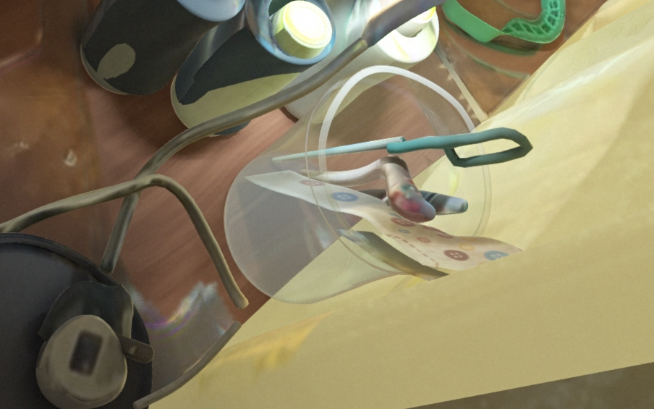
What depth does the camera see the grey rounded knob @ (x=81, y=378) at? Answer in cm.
48.0cm

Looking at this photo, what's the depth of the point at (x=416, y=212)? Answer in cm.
58.8cm

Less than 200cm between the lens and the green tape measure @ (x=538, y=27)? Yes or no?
Yes

